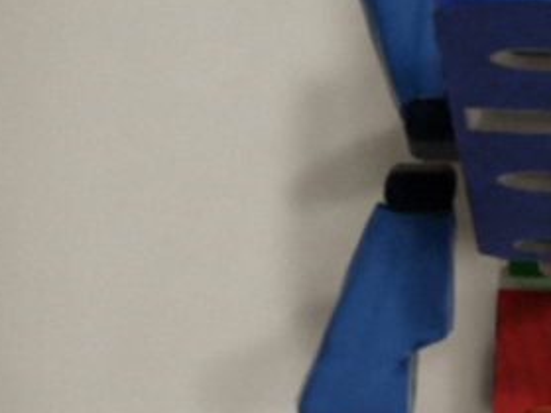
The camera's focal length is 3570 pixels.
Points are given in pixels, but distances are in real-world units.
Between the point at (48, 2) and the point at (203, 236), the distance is 60mm.
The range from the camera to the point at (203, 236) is 756mm.
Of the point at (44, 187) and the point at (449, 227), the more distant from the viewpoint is the point at (44, 187).
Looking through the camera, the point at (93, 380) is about 757mm away.
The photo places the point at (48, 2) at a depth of 762mm.
